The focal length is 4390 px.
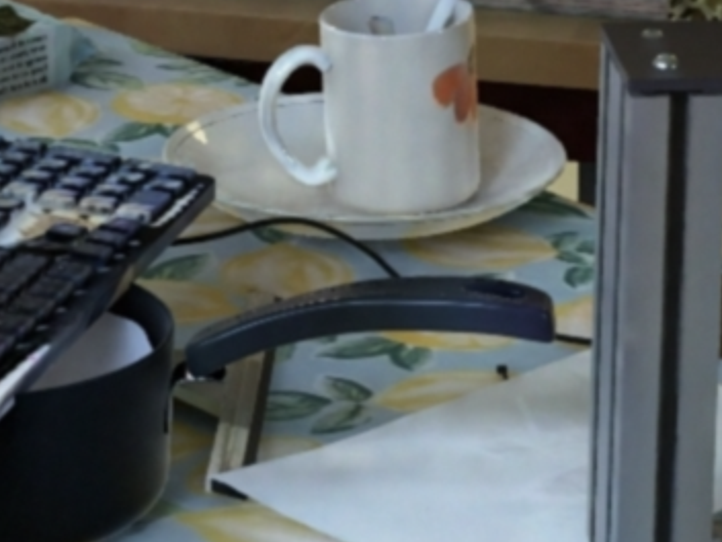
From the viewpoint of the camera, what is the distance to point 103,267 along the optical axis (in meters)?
2.02

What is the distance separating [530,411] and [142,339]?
203 mm

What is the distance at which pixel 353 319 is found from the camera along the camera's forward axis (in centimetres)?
192.7

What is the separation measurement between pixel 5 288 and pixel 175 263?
0.33 metres

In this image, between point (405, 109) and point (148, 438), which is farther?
point (405, 109)

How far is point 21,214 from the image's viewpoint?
2072mm

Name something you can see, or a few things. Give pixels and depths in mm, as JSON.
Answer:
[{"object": "black pan", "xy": [31, 473], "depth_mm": 1902}, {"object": "white paper", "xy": [462, 452], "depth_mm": 2039}, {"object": "white mug", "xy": [394, 140], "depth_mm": 2329}]

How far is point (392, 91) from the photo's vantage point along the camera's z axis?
232.0 cm

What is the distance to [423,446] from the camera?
2.05m

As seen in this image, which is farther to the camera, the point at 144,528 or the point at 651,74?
the point at 144,528

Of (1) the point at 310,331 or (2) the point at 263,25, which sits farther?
(2) the point at 263,25

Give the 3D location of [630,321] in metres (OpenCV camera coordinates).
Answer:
(0.107, 0.020, 1.742)

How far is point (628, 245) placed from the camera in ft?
5.68

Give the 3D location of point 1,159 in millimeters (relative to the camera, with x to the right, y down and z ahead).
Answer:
(-174, -54, 2126)

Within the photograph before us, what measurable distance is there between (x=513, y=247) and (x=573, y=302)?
8.8cm

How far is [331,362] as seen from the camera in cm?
216.1

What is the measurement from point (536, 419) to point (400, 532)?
155 mm

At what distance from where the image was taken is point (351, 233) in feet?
7.50
